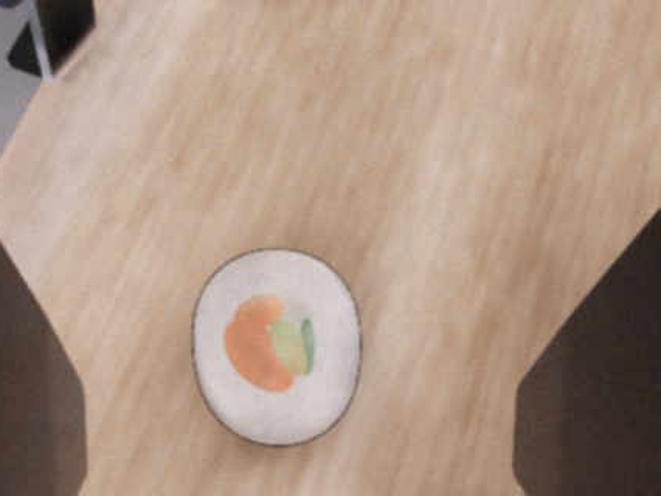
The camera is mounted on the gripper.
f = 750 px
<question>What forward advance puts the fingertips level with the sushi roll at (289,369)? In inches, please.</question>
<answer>1.8 inches</answer>
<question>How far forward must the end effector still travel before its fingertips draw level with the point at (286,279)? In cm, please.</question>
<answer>5.1 centimeters</answer>
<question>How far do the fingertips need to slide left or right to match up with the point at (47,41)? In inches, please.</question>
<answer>left: 2.3 inches</answer>
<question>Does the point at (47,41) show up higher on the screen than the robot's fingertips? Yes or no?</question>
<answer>yes</answer>
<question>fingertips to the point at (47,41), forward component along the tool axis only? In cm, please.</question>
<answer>10.3 centimeters</answer>
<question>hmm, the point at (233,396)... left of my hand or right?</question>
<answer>left</answer>
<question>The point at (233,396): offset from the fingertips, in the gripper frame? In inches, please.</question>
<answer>left: 0.4 inches, down: 0.5 inches and forward: 1.8 inches</answer>
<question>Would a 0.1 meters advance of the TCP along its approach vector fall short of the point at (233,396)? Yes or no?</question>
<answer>no</answer>
